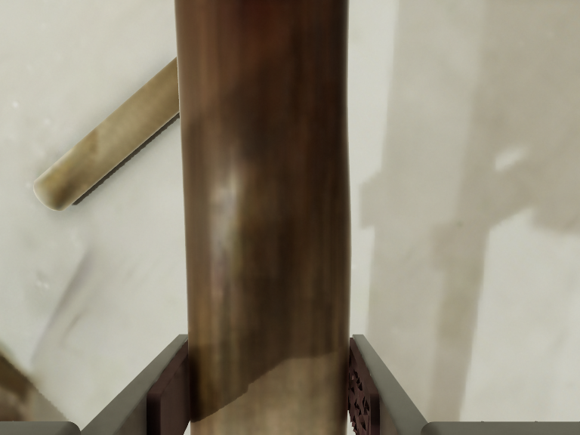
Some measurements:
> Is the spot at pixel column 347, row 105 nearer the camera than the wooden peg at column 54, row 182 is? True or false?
True
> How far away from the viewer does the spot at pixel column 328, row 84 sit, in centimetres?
14 centimetres
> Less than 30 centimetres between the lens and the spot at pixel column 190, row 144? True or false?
True
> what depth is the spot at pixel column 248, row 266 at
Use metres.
0.15 metres
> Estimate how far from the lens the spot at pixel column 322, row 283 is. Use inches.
6 inches
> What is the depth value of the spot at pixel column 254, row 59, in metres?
0.13 metres
